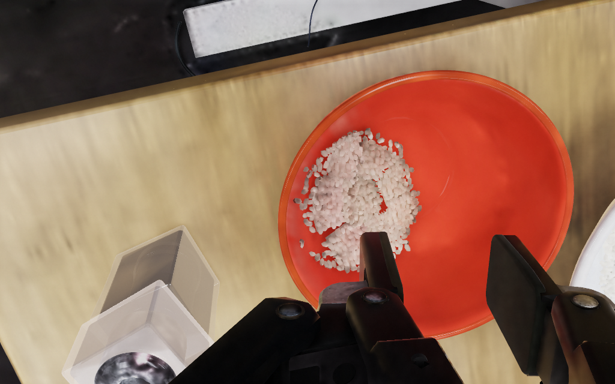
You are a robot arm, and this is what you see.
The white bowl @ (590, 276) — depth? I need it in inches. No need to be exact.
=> 11 inches
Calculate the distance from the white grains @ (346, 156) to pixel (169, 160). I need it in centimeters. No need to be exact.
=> 8 centimeters
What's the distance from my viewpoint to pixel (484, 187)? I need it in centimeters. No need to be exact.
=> 26 centimeters
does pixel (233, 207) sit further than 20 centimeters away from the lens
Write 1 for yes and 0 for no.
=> 1
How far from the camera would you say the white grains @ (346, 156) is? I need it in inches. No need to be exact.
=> 10 inches
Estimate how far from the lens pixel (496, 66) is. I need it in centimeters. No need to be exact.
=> 25 centimeters
